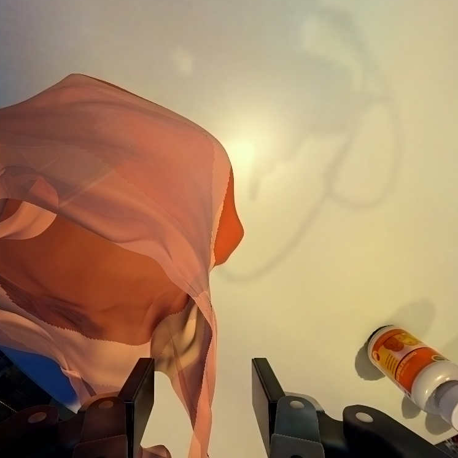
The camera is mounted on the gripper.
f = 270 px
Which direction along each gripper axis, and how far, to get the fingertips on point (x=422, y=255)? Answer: right: 25.4 cm / up: 5.4 cm / forward: 17.8 cm
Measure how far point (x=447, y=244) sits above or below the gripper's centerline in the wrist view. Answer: up: 6.7 cm
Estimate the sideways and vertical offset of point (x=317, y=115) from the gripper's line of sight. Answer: right: 11.1 cm / up: 19.4 cm
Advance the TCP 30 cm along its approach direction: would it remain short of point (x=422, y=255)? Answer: no
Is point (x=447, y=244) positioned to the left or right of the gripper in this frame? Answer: right
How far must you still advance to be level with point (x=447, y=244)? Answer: 17.8 cm
